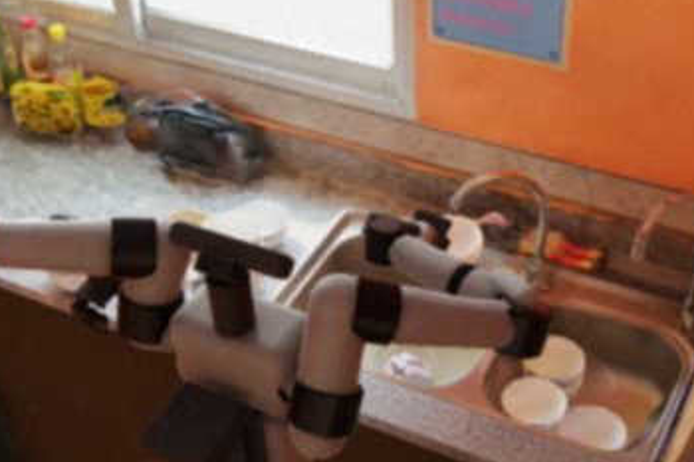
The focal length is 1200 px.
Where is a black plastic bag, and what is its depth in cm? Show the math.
Location: (179, 117)
Endpoints: (105, 101), (267, 166)
Apparent span = √((267 - 105)² + (166 - 101)²) = 175 px
Actual span ≈ 41.5 cm
Distance = focal length × actual span / apparent span = 1200 × 41.5 / 175 = 284.6 cm
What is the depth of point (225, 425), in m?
1.618
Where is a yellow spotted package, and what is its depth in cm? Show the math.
Location: (54, 110)
Endpoints: (11, 102), (78, 114)
Apparent span = √((78 - 11)² + (114 - 102)²) = 68 px
Actual span ≈ 16.7 cm
Distance = focal length × actual span / apparent span = 1200 × 16.7 / 68 = 294.7 cm
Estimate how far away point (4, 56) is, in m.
2.875
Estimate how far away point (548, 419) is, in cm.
225.5
